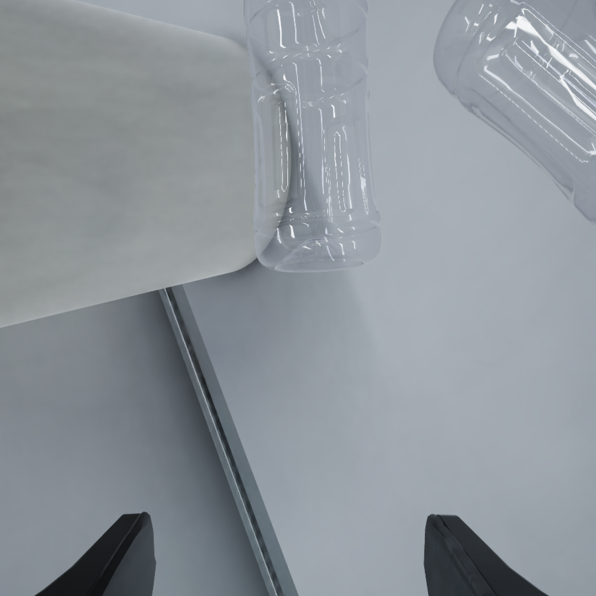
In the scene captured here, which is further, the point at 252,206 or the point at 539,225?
the point at 252,206

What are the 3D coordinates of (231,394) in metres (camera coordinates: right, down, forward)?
(-0.049, 0.072, 0.476)

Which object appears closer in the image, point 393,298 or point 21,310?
point 21,310

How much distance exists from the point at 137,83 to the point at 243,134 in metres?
0.069

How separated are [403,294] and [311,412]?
11.2cm

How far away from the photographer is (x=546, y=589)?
1.053ft

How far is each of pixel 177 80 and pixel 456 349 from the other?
0.201 metres

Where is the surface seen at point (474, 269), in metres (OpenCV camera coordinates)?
(0.088, -0.014, 0.323)

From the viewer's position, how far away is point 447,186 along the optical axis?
32.7cm

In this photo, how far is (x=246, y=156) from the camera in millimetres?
368

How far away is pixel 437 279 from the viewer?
1.111 feet

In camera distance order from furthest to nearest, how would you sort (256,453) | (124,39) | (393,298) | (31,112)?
(256,453) > (393,298) > (124,39) > (31,112)

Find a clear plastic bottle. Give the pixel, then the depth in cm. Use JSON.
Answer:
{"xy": [339, 227], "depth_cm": 29.5}

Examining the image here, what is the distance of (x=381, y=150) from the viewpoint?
35.1cm

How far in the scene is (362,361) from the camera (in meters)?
0.383

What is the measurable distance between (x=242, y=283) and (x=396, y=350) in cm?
13.2

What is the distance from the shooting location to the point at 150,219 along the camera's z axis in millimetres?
330

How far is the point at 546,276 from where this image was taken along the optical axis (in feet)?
0.978
